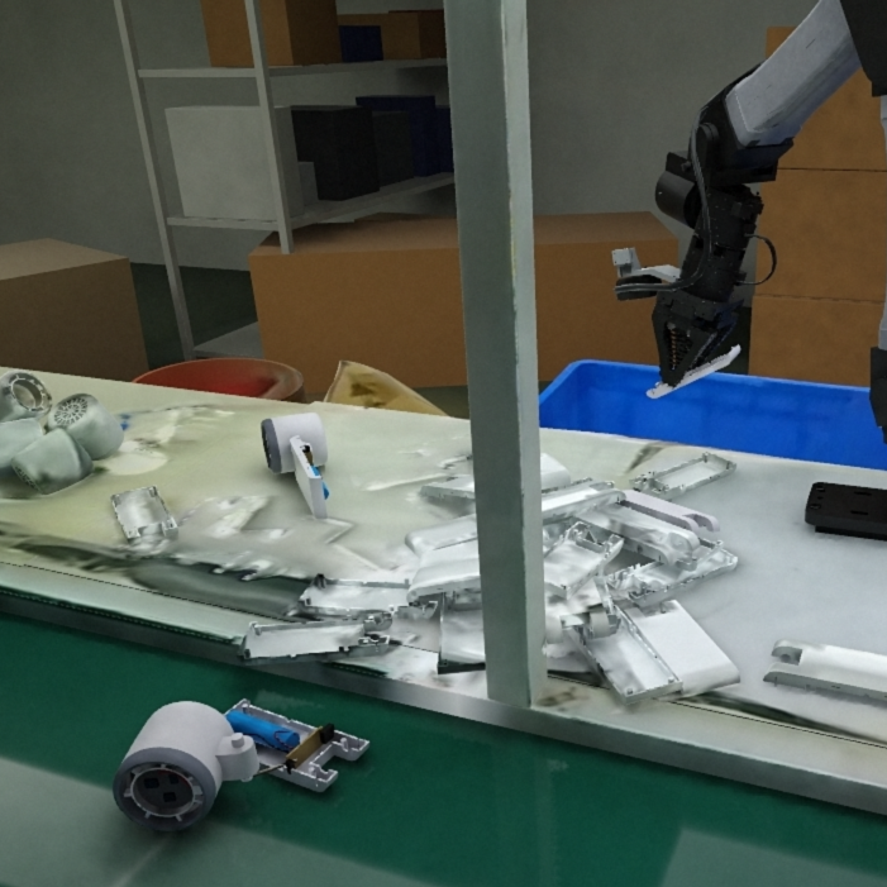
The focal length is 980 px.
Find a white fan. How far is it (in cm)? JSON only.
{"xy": [161, 771], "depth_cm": 54.5}
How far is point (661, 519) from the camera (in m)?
0.803
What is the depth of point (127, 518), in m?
0.880
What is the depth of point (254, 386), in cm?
255.9
